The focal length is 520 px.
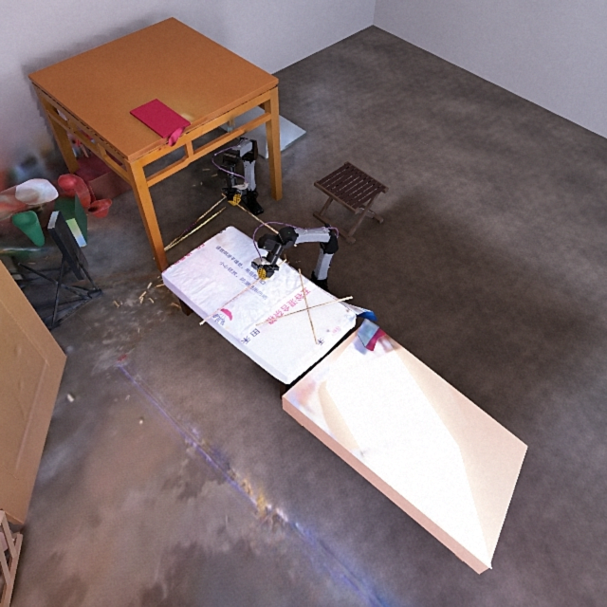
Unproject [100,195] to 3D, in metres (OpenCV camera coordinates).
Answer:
(-1.243, -0.658, 3.208)

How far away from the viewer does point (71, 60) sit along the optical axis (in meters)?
2.764

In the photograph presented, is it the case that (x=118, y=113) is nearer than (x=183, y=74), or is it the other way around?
(x=118, y=113)

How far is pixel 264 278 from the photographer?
8.152ft

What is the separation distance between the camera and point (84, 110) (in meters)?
2.500

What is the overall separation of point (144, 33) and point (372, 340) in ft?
7.021

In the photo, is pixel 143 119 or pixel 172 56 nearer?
pixel 143 119

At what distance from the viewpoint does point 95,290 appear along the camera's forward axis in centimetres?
282.7

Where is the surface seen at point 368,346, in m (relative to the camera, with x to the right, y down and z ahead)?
(0.293, 0.194, 2.364)

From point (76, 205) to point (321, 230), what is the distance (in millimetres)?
1484

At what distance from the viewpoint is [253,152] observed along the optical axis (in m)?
2.927

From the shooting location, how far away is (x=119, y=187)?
327.5 cm

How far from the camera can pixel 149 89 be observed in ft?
8.566

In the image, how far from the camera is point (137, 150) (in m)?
2.327

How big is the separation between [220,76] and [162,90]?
1.003 feet

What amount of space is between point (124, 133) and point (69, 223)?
0.770 m
